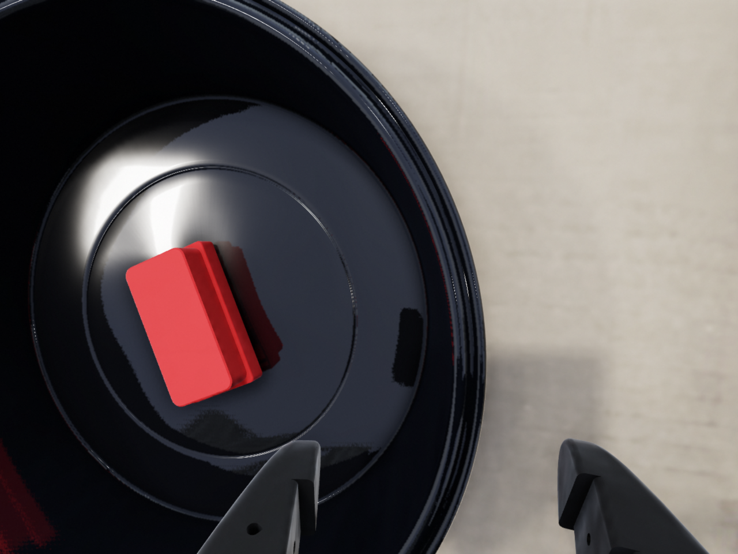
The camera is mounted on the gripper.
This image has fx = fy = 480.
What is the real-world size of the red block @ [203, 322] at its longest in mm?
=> approx. 37 mm
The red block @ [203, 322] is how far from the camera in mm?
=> approx. 115 mm
